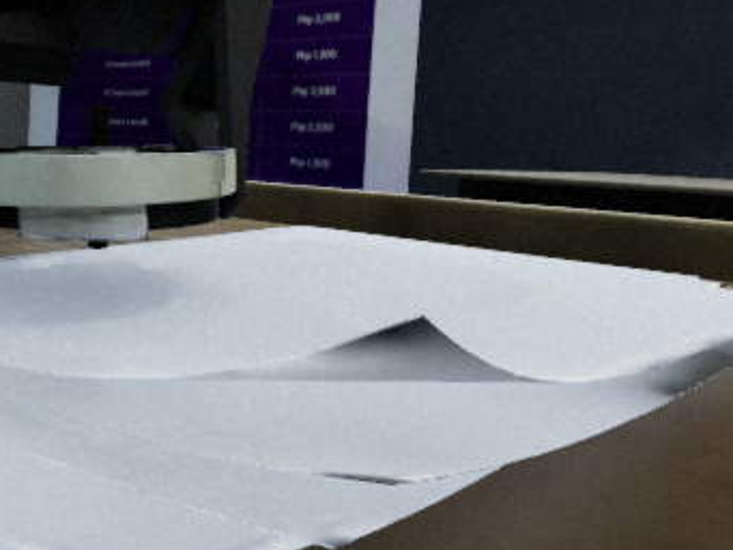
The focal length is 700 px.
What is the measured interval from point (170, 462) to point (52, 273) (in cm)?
16.1

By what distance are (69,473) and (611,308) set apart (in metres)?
0.187

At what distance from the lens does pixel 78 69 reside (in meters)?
1.152

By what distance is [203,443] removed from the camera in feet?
0.308

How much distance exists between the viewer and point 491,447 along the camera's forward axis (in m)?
0.102

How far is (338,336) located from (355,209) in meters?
0.321

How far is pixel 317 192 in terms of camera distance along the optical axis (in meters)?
0.505

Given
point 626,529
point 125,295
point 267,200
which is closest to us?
point 626,529

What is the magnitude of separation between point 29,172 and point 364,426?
0.103 metres

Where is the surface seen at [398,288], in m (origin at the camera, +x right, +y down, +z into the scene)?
(0.010, 0.004, 0.246)

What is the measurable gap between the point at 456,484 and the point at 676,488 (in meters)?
0.053

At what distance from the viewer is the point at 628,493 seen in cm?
12.7

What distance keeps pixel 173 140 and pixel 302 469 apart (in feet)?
3.379

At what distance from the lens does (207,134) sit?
0.245 metres

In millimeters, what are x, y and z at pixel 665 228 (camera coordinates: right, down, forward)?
(156, -26, 386)

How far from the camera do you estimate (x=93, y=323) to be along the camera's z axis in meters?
0.170

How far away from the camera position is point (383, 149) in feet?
2.778

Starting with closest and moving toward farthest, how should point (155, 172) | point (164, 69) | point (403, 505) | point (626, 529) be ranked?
1. point (403, 505)
2. point (626, 529)
3. point (155, 172)
4. point (164, 69)

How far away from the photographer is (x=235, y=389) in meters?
0.130

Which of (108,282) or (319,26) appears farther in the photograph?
(319,26)

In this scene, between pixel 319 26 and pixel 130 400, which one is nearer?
pixel 130 400

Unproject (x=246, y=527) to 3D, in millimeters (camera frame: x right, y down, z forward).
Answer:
(-13, 27, 78)

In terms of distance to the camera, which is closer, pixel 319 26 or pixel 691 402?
pixel 691 402
